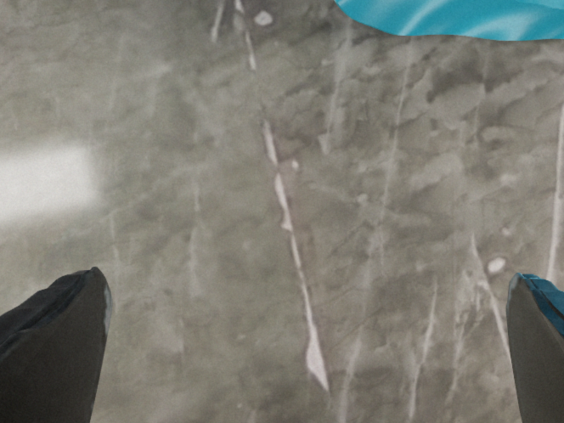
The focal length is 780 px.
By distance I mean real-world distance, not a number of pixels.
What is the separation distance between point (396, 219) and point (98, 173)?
0.399 feet

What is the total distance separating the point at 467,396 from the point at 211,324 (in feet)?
0.365

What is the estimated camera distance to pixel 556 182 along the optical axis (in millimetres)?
343

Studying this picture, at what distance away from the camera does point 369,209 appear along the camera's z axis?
0.325 m

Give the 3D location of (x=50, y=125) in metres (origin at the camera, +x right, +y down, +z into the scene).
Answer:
(-0.088, -0.033, 0.305)

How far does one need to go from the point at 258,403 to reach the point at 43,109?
0.459ft

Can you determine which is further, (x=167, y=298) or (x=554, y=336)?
(x=167, y=298)

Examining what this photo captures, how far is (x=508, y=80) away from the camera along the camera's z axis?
343mm

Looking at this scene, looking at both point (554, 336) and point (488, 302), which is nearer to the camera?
point (554, 336)

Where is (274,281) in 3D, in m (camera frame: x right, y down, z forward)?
(-0.003, 0.028, 0.315)

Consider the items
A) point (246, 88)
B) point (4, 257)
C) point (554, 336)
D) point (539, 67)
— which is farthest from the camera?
point (539, 67)

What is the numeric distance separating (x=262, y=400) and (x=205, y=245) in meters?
0.065

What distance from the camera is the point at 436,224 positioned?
0.330 metres

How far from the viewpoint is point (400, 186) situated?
329 mm

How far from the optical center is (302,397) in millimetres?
312

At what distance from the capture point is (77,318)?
0.436 ft

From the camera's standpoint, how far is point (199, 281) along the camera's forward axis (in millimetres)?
309

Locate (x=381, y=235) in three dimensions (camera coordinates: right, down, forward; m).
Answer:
(0.042, 0.010, 0.325)

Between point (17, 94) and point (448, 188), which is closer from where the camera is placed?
point (17, 94)

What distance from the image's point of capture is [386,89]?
0.332 m

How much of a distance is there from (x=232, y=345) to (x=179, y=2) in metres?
0.139

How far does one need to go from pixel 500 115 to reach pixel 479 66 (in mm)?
23

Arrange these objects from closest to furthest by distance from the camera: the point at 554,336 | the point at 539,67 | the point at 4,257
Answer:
the point at 554,336, the point at 4,257, the point at 539,67
